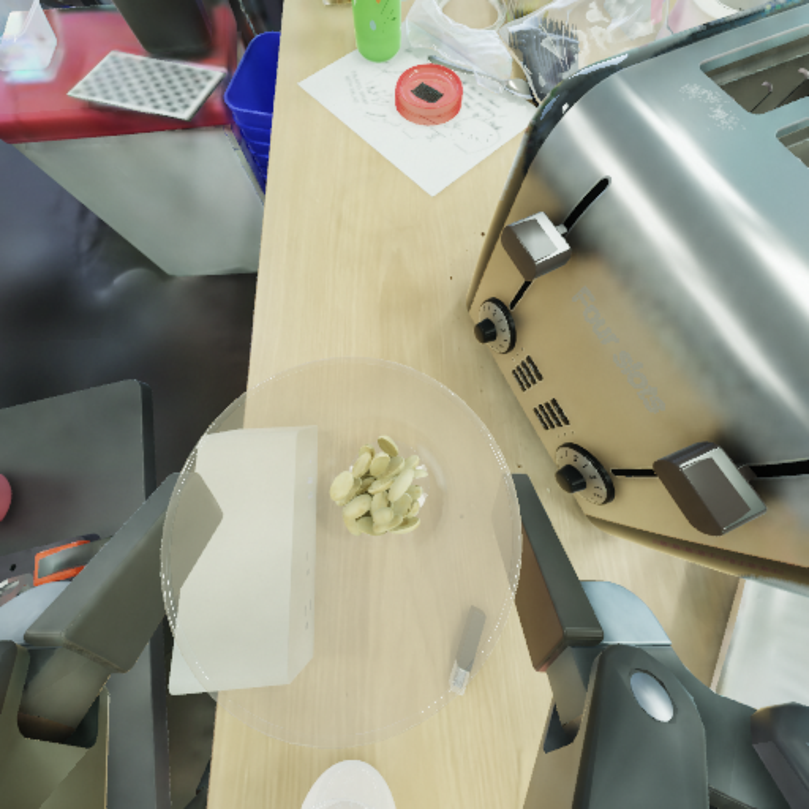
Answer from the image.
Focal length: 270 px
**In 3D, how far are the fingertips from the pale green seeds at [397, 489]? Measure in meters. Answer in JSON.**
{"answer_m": 0.051}

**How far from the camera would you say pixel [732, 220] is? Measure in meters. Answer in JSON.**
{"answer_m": 0.105}

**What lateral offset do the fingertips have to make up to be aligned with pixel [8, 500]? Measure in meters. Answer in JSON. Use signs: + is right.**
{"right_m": -0.369}

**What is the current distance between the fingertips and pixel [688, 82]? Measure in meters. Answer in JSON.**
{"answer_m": 0.218}

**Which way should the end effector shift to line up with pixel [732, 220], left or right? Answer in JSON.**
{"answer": "right"}

